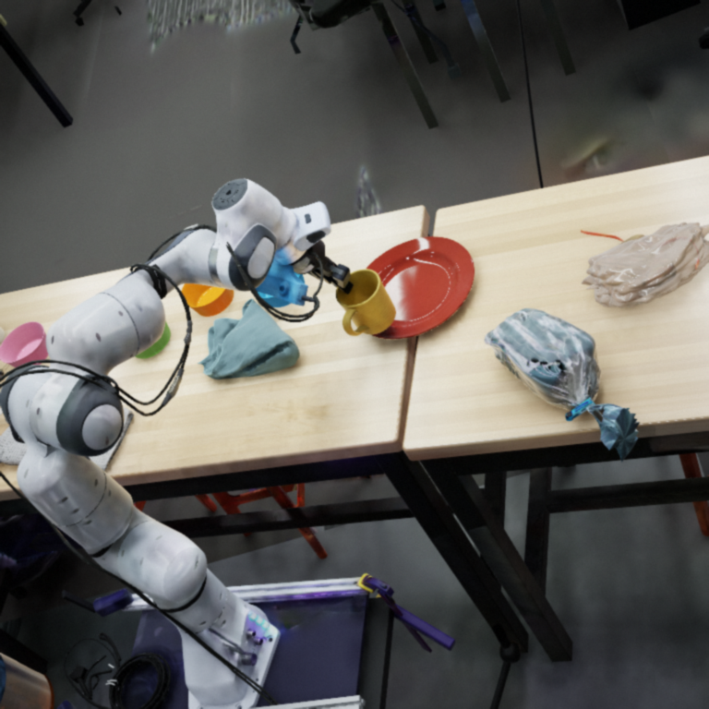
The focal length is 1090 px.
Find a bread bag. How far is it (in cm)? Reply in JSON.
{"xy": [542, 338], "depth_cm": 181.2}
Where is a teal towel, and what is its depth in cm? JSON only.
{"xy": [227, 350], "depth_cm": 221.8}
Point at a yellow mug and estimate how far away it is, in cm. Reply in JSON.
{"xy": [375, 299], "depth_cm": 198.9}
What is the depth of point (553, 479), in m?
2.893
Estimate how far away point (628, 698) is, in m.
2.457
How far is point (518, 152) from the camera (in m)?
3.768
